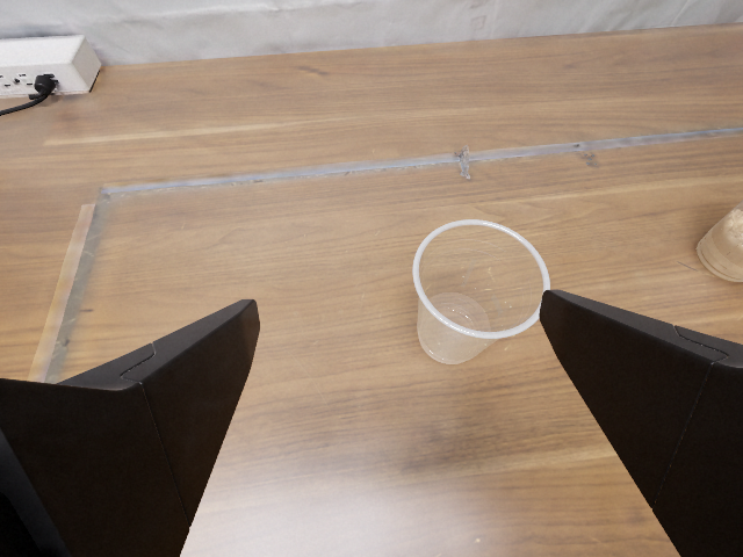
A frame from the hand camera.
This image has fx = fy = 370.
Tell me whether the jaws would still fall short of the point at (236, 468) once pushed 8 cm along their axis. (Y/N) Y.
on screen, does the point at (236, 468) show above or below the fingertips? The point at (236, 468) appears below the fingertips in the picture.
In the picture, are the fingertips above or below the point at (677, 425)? In the picture, the fingertips are above the point at (677, 425).
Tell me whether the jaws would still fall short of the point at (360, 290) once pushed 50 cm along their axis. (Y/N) N.
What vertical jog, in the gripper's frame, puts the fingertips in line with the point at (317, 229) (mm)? The up/down offset of the point at (317, 229) from the tool axis, in the gripper frame, is 64 mm down.
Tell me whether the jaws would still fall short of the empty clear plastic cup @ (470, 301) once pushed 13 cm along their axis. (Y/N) Y.
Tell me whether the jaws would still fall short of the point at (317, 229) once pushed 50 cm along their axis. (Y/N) N.
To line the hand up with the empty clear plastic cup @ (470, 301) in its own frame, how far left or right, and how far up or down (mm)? The gripper should go 94 mm right and 109 mm down.
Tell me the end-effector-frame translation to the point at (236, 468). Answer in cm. In the end effector's frame, the offset from the fingertips to the point at (236, 468) is 11.9 cm left, 21.4 cm down and 12.3 cm forward.
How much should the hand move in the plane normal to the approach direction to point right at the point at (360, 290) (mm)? In the gripper frame, pointing the fingers straight at the point at (360, 290) calls for a shift of 14 mm left and 113 mm down.
